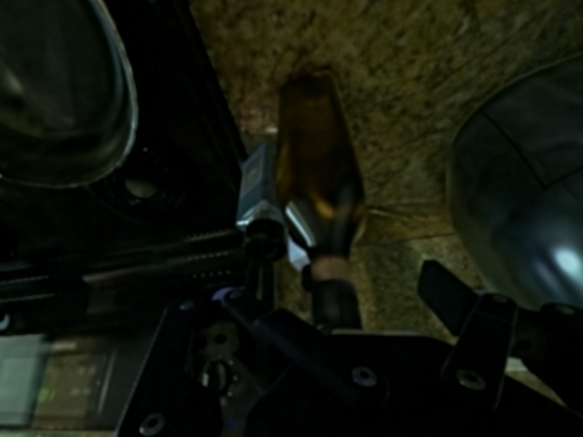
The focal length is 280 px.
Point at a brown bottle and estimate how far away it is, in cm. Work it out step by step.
Pixel: (307, 197)
Edges: (275, 193), (361, 168)
Apparent span = √((361 − 275)² + (193 − 168)²) = 90 px
Actual span ≈ 6.9 cm
Distance = focal length × actual span / apparent span = 280 × 6.9 / 90 = 21.5 cm
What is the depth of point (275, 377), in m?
0.10
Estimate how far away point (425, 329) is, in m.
0.46
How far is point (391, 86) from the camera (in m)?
0.35
